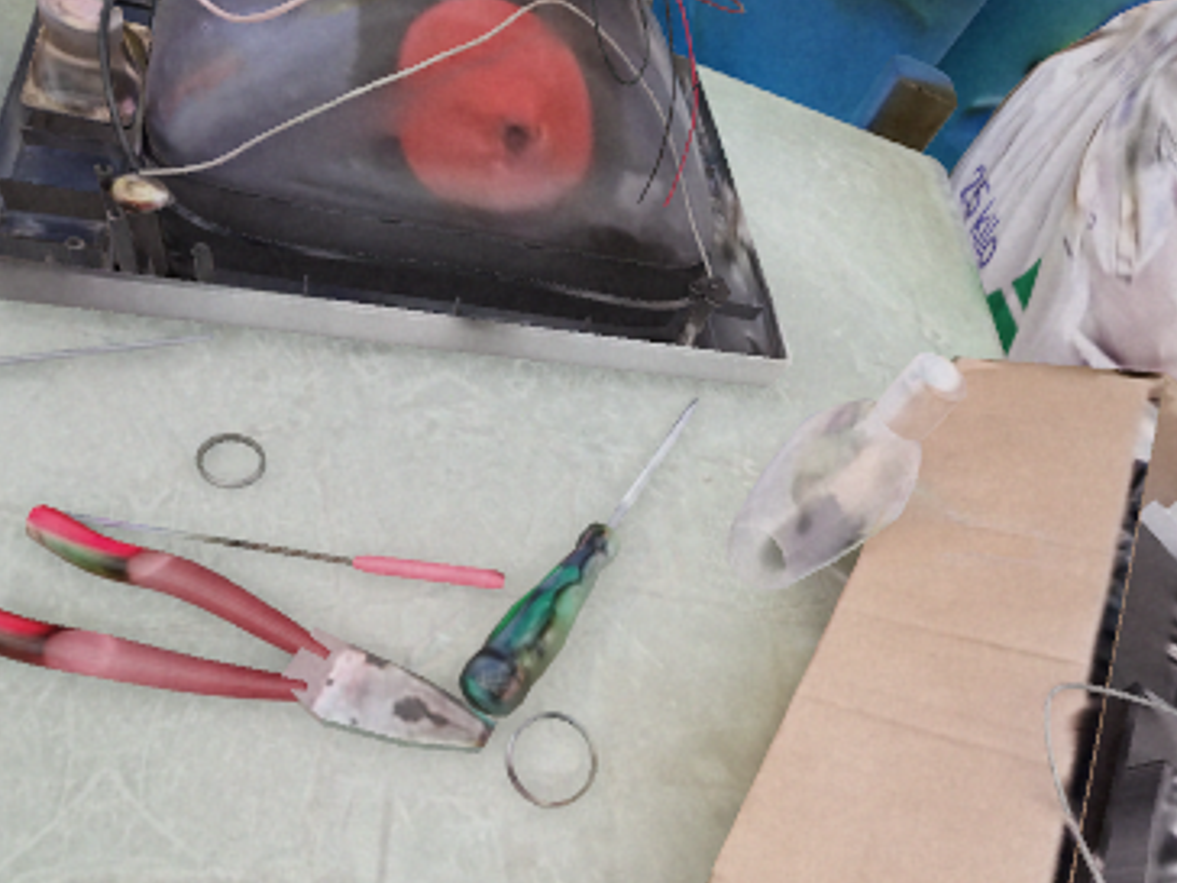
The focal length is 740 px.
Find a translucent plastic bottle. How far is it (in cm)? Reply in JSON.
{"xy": [806, 515], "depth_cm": 36.6}
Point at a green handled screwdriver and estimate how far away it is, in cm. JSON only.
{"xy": [567, 583], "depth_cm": 36.8}
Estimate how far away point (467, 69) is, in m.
0.350
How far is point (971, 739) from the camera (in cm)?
28.8
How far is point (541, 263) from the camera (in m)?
0.418
